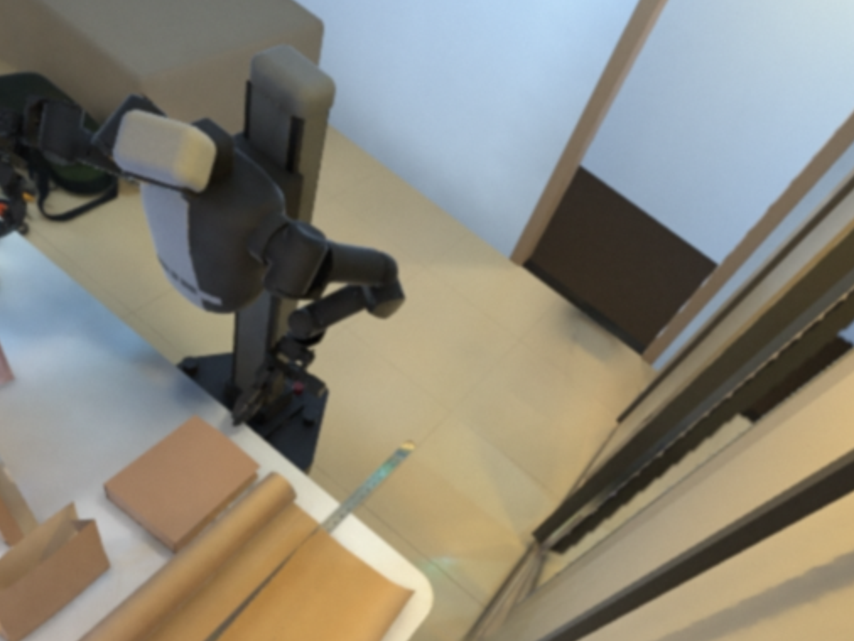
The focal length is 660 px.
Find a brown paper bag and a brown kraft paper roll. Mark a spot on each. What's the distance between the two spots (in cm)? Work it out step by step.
Brown paper bag: pixel (12, 515), depth ≈ 132.3 cm
Brown kraft paper roll: pixel (194, 577), depth ≈ 138.8 cm
Gap across the image ≈ 37.0 cm
Depth gap = 138.8 − 132.3 = 6.5 cm
Straight-line distance = √(gap across the image² + depth gap²) = √(37.0² + 6.5²) = 37.6 cm
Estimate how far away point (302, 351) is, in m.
1.72
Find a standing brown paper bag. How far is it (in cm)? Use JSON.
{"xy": [16, 576], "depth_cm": 123.5}
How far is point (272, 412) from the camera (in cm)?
216.6
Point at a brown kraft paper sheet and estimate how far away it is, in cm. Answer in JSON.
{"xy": [333, 618], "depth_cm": 150.0}
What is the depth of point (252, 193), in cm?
127.5
